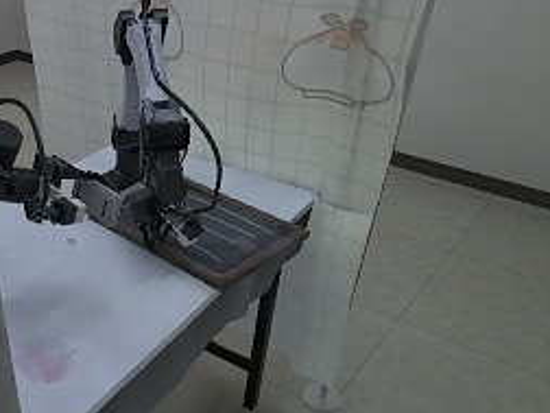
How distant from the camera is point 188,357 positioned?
1164 mm

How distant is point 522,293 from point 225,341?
1.24 m

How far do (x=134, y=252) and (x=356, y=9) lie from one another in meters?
0.65

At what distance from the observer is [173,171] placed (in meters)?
1.07

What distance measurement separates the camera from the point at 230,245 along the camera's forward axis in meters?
1.29

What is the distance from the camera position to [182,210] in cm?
114.5

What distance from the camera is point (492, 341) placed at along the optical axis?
2354mm

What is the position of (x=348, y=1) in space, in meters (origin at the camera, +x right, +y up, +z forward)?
(0.121, 0.394, 1.360)

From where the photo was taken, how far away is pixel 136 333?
102.1 centimetres

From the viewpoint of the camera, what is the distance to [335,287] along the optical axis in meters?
1.62

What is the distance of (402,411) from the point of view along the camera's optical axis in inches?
77.51

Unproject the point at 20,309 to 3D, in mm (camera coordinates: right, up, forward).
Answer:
(-469, -186, 1031)

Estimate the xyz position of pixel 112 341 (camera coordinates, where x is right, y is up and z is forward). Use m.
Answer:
(-0.282, -0.233, 0.991)

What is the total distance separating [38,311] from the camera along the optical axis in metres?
1.03
